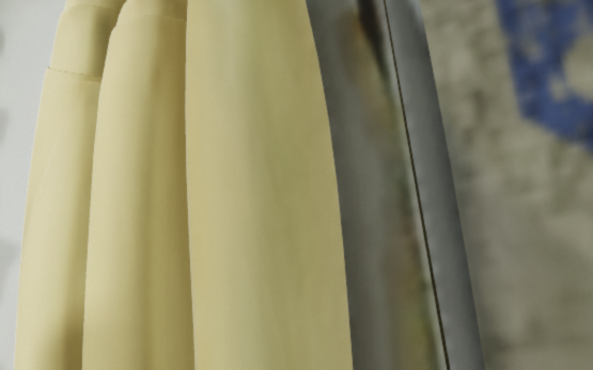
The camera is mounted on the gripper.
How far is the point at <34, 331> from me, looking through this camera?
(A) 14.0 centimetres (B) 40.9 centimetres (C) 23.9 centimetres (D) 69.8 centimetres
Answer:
A
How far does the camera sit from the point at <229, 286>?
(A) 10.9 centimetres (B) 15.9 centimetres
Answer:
A
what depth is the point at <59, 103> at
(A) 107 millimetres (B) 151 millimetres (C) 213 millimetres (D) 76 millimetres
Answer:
B
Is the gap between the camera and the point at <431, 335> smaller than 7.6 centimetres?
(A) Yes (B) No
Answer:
B
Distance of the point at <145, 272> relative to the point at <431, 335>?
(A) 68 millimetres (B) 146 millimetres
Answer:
A
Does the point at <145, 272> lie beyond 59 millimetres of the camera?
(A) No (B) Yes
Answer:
B
